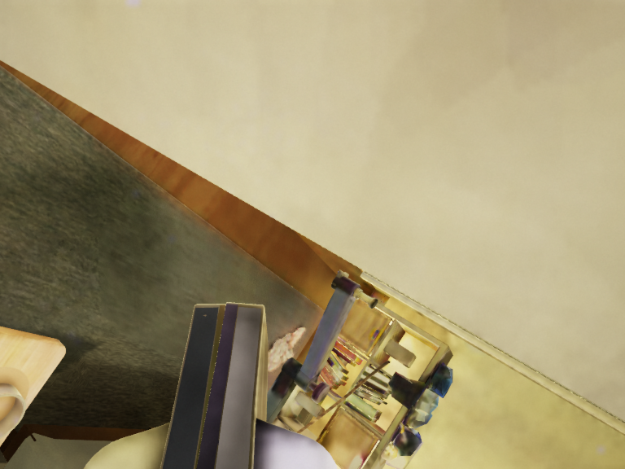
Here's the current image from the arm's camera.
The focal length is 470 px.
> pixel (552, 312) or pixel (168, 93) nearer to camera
pixel (552, 312)
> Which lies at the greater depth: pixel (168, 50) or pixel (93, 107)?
pixel (93, 107)
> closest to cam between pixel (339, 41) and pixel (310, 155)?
pixel (339, 41)
